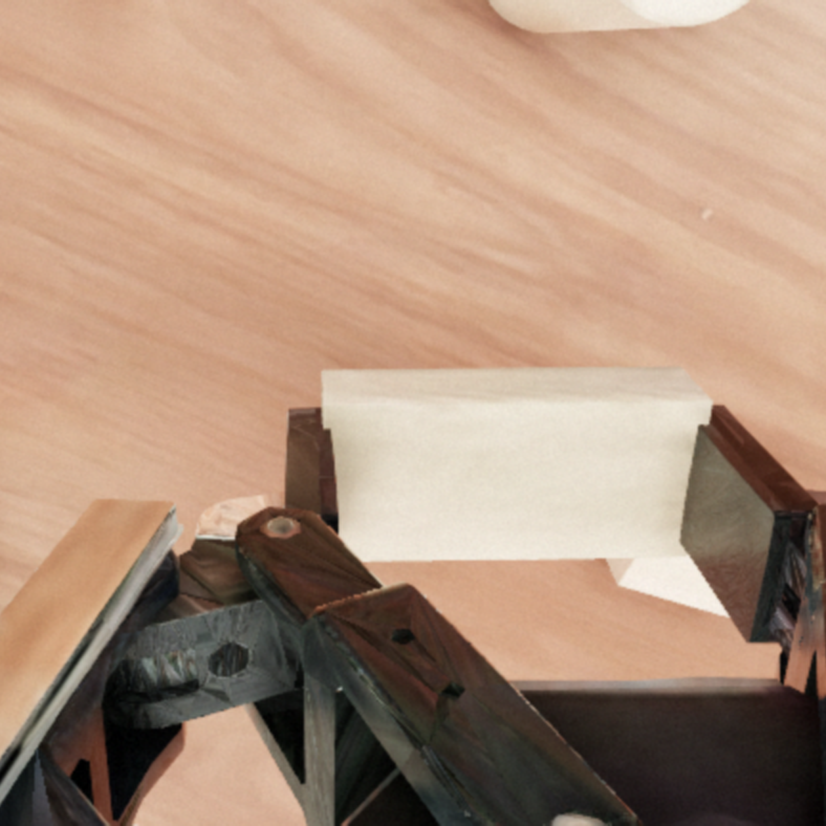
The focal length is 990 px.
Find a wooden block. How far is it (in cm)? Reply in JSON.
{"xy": [603, 425], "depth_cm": 15.4}
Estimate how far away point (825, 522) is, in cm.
12.1
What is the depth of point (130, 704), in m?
0.116
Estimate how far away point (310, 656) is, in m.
0.102
